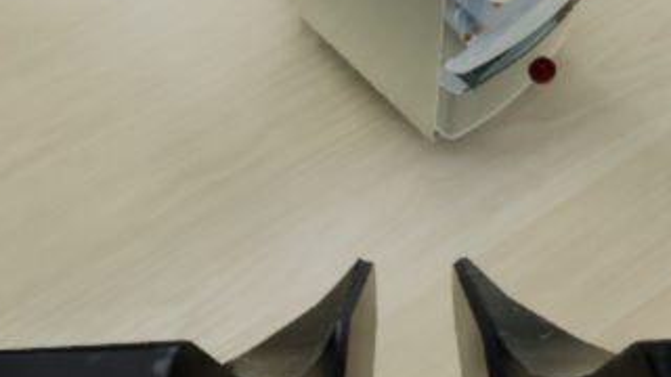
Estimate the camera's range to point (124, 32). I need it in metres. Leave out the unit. 0.39
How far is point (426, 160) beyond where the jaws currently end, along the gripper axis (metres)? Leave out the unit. 0.17
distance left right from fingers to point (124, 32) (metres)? left by 0.21
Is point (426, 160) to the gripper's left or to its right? right
